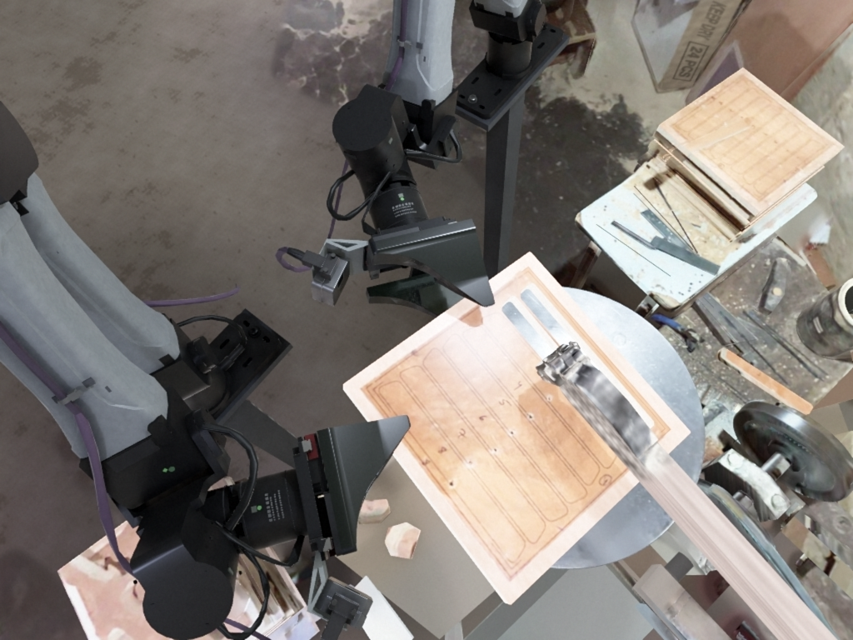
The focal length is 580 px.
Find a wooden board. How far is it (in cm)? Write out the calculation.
Location: (751, 156)
Opposite edges: (701, 95), (800, 181)
Apparent span = sqrt((800 - 701)^2 + (181 - 95)^2) = 131 px
Physical span: about 23.7 cm
Distance from the camera = focal length * physical span / apparent span = 580 * 23.7 / 131 = 104.9 cm
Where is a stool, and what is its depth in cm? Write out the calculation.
Location: (658, 291)
Opposite edges: (651, 187), (721, 274)
Apparent span = sqrt((721 - 651)^2 + (274 - 187)^2) = 112 px
Physical span: about 22.4 cm
Distance from the camera = focal length * physical span / apparent span = 580 * 22.4 / 112 = 116.0 cm
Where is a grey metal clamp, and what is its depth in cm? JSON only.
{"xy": [555, 378], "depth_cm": 49.1}
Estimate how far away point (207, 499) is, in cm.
46.7
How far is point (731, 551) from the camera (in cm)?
43.8
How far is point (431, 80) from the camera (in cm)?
57.2
